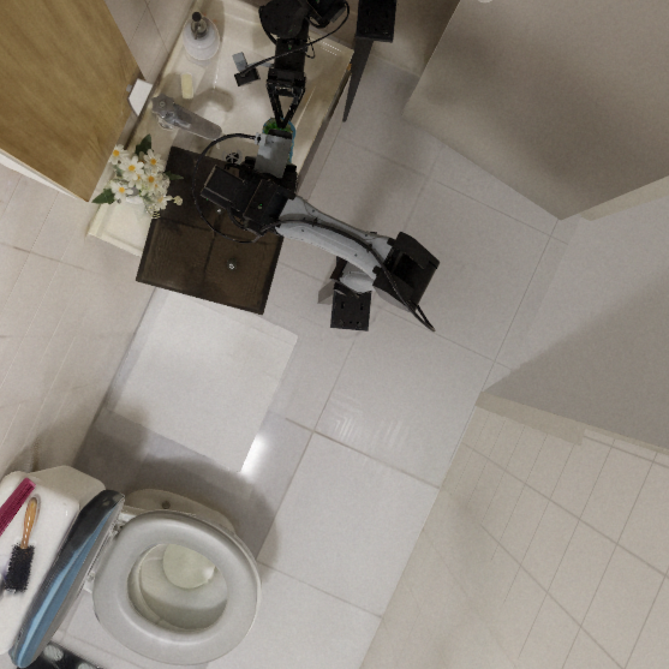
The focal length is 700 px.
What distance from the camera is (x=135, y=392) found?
232.3cm

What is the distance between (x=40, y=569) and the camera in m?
1.563

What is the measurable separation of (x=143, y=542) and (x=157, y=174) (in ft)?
3.475

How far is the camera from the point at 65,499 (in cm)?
157.3

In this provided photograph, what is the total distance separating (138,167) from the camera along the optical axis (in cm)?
127.5

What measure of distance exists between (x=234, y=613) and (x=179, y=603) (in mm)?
275

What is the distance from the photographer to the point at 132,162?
4.180 feet

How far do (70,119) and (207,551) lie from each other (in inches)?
54.52

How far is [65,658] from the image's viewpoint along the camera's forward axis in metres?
2.301

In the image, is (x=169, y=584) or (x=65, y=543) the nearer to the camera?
(x=65, y=543)

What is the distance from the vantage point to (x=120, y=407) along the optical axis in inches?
91.36

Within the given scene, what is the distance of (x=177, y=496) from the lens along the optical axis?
231.7cm

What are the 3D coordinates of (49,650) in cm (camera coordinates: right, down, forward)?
(-93.0, 103.1, 229.7)

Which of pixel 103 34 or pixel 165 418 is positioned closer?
pixel 103 34

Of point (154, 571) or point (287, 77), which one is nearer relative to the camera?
point (287, 77)

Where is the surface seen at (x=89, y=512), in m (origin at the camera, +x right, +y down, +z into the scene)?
(-0.562, 0.407, 1.606)

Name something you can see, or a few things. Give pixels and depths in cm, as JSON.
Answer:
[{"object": "daisy bouquet", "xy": [142, 179], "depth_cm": 130.4}, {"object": "toilet lid", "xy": [54, 593], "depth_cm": 146.3}, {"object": "grey toilet seat", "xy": [224, 553], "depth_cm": 191.0}]

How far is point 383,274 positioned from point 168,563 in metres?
1.492
